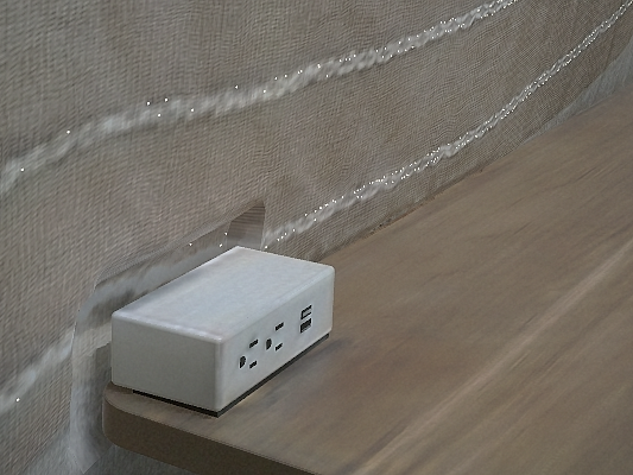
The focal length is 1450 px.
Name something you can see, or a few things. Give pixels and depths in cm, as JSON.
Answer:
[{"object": "white power socket box", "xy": [235, 302], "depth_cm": 82.5}]

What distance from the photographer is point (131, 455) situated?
862 mm

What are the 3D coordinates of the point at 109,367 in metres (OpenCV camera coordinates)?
(-0.120, 0.075, 0.842)

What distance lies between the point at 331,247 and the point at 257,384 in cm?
22.8

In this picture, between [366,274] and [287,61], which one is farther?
[366,274]

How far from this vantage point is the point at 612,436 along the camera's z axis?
799 millimetres

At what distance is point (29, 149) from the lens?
26.69 inches

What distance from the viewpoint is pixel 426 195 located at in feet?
3.829

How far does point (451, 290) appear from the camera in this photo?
3.265 feet

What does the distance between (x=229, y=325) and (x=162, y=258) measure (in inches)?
3.66

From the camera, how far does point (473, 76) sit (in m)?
1.180

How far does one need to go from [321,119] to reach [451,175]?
27.5 centimetres

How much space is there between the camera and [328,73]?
0.935 meters

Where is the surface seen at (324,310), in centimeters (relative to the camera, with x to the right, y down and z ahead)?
(0.5, 4.5, 88.7)

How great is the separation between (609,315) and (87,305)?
0.363 meters

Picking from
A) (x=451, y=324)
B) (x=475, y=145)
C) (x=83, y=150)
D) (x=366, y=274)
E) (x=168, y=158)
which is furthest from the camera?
(x=475, y=145)

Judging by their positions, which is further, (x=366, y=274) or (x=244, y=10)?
(x=366, y=274)

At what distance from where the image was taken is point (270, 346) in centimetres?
82.7
